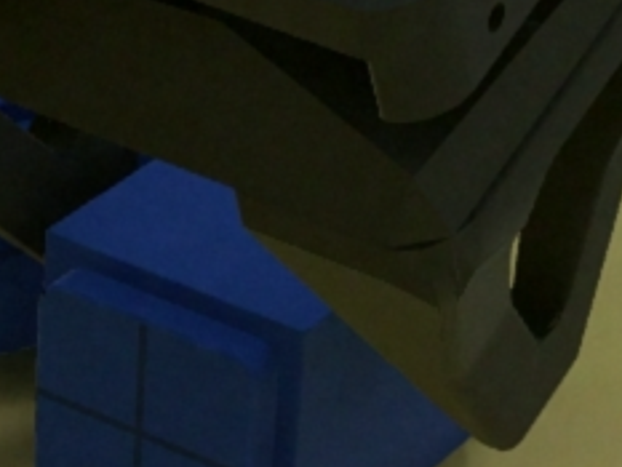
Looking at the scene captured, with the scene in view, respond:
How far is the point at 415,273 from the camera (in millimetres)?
288

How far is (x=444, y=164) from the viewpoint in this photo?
28.1 cm

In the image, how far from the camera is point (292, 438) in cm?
36.1

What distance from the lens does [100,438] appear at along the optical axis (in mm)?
370

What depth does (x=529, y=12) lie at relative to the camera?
10.99 inches

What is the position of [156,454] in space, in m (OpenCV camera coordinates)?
(-0.016, 0.022, 0.366)

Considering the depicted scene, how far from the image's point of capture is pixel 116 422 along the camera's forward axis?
0.367 metres

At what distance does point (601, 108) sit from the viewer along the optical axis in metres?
0.339

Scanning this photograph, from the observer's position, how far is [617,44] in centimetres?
29.9

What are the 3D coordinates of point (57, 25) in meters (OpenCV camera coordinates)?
(-0.021, -0.017, 0.295)

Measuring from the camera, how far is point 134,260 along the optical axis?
365mm
